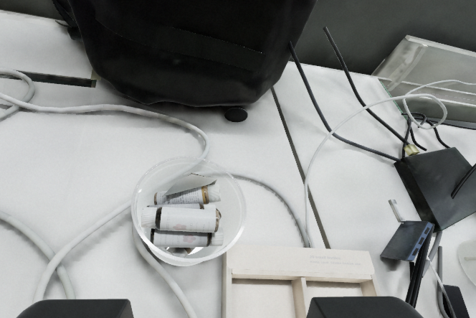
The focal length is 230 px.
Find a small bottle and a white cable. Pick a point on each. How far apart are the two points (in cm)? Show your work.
Small bottle: pixel (200, 222), depth ≈ 23.8 cm
White cable: pixel (5, 217), depth ≈ 23.7 cm
Difference in the image plane ≈ 19.7 cm
Depth difference = 23.8 − 23.7 = 0.1 cm
Distance = √(difference in the image plane² + depth difference²) = √(19.7² + 0.1²) = 19.7 cm
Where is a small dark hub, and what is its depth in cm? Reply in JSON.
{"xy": [398, 244], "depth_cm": 35.7}
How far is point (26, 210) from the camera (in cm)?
26.3
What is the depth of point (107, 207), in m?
0.288
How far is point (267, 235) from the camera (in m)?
0.325
